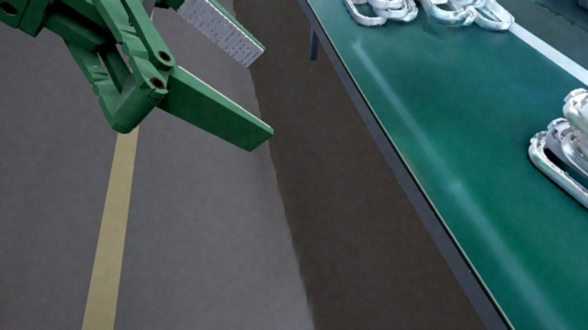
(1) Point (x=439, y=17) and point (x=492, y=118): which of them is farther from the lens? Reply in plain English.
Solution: Point (x=439, y=17), by depth.
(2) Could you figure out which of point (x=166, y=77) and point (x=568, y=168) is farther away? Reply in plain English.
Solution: Point (x=568, y=168) is more distant.
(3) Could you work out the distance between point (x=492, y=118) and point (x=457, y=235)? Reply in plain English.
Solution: Straight line: 19.6 centimetres.
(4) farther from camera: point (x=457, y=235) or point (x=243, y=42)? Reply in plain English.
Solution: point (x=457, y=235)
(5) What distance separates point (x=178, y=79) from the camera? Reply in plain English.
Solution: Looks like 14.4 centimetres.
